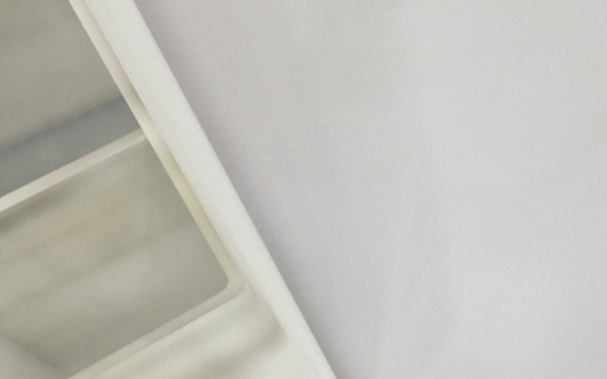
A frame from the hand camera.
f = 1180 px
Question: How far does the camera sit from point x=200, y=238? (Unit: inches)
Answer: 10.8 in

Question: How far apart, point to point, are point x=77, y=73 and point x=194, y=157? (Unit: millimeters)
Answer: 45 mm

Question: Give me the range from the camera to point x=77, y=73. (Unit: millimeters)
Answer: 289 mm

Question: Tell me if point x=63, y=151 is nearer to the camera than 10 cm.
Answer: no

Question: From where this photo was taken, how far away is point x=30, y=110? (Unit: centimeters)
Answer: 29.6 cm

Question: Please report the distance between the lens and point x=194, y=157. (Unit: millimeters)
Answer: 263 mm

